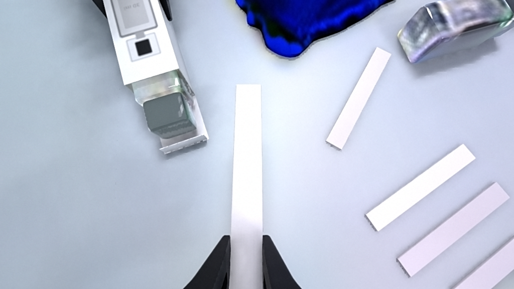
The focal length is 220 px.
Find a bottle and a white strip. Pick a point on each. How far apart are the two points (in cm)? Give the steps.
Bottle: pixel (427, 32), depth ≈ 19.2 cm
White strip: pixel (249, 160), depth ≈ 12.0 cm
Difference in the image plane ≈ 18.6 cm
Depth difference = 19.2 - 12.0 = 7.2 cm
Straight-line distance = √(difference in the image plane² + depth difference²) = √(18.6² + 7.2²) = 19.9 cm
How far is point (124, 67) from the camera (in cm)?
16.3
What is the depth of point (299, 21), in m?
0.200
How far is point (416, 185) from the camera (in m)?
0.188
